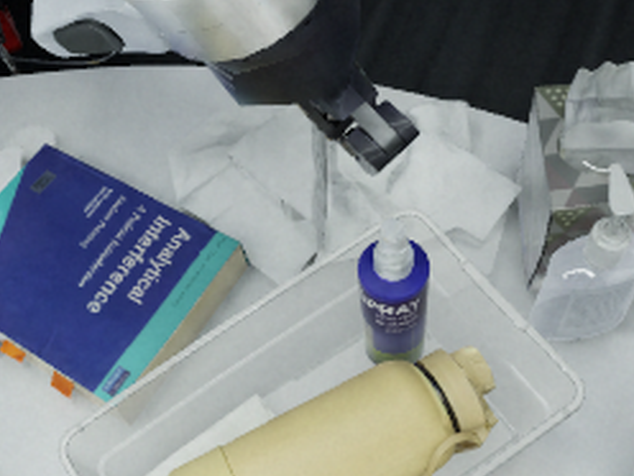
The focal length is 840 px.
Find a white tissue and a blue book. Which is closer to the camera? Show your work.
White tissue: pixel (607, 113), depth ≈ 62.7 cm
Blue book: pixel (72, 226), depth ≈ 78.3 cm
Compare the depths: 62.7 < 78.3
Closer to the camera: white tissue
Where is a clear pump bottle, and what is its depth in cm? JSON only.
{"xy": [591, 300], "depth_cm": 63.5}
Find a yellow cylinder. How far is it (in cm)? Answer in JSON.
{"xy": [400, 400], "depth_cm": 60.6}
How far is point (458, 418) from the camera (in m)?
0.62
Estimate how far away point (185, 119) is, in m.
0.87
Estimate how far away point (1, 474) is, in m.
0.73
